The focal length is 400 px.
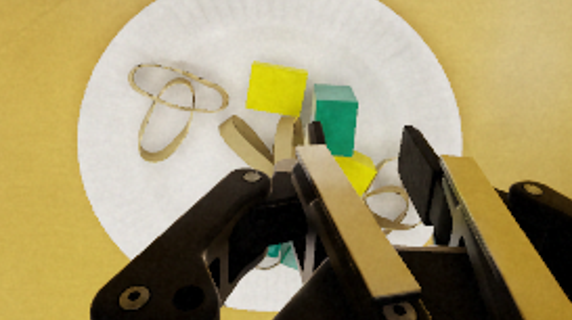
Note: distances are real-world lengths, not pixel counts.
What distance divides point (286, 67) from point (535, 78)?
153 millimetres

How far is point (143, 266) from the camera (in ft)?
0.29

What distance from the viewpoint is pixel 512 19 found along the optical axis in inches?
8.45

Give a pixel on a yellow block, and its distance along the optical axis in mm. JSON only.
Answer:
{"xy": [283, 86], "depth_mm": 225}

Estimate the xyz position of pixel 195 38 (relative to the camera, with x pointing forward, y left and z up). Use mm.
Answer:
(213, 50, 71)

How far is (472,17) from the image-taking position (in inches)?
8.45

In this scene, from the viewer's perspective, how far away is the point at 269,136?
0.25m

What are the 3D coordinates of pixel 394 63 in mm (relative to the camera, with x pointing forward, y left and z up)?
(214, -62, 57)

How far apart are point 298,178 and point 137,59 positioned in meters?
0.14

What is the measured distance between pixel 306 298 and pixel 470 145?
0.677 ft

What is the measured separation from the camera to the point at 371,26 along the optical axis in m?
0.20

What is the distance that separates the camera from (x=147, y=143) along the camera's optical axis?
0.25 meters

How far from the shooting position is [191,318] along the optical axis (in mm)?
79

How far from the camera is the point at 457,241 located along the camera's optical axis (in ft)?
0.35
